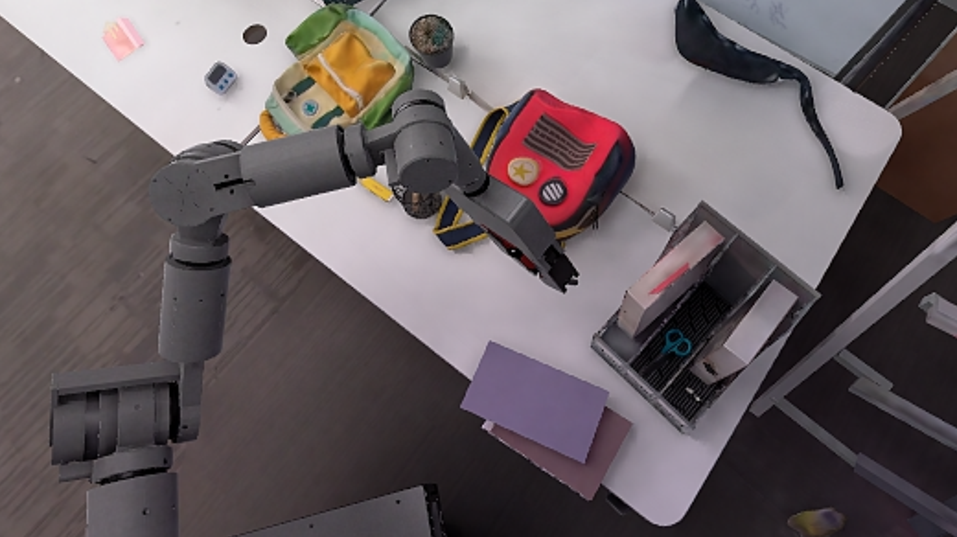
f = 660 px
### Range to the black strap at pixel 702,41 in meters?
1.5 m

